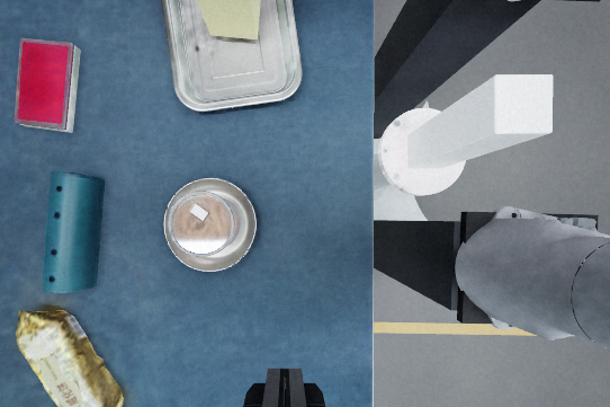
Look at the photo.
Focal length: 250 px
up-down alignment to the surface at (161, 167), tool frame (cm): up: 14
approach-axis distance from the fingertips to the teal half-cylinder @ (68, 272) (cm): 25
L/R of the yellow snack package @ (91, 383) w.r.t. gripper: left
fingertip approach distance the surface at (161, 167) (cm): 29
